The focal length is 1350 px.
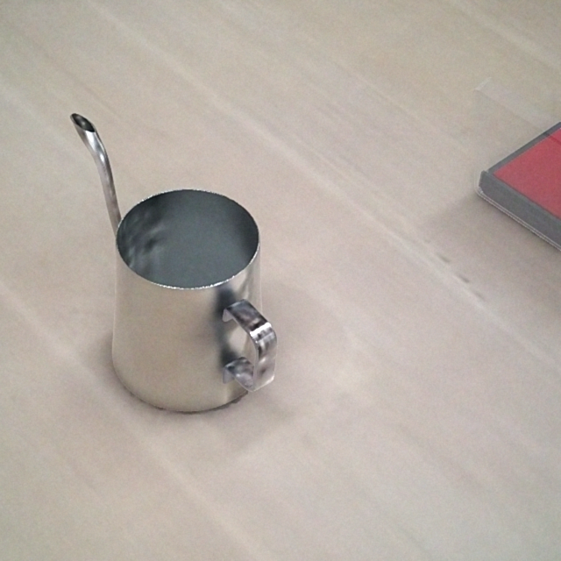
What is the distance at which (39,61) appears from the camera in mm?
805

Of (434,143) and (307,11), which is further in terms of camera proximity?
(307,11)

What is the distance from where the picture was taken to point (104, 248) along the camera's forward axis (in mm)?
698

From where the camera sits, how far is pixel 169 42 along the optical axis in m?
0.82

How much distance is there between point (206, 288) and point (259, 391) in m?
0.08

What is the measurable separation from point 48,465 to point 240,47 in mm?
325

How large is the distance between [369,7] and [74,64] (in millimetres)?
192

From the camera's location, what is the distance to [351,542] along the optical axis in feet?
1.91

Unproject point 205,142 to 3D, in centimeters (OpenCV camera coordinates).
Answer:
(-4.2, -7.8, 76.1)

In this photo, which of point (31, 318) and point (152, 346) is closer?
point (152, 346)

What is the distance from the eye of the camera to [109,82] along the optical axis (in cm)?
79.4

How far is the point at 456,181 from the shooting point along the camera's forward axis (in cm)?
74.6

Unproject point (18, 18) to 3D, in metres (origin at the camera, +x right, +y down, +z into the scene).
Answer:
(-0.162, -0.162, 0.835)

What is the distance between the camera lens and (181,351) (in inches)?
23.55

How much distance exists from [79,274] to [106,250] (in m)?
0.02

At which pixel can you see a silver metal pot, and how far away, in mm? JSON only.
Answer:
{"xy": [202, 281], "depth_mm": 664}

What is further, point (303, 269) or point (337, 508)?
point (303, 269)

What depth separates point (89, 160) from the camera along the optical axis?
2.446 feet
